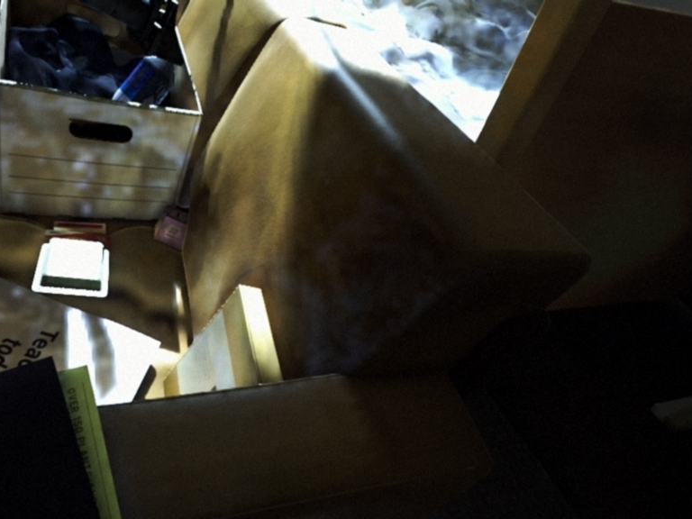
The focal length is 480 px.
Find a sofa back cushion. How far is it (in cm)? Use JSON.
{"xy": [445, 252], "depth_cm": 40.9}
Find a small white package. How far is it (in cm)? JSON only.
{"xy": [68, 274], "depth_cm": 73.2}
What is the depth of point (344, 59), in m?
0.65
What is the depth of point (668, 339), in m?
1.77
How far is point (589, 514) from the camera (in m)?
1.17
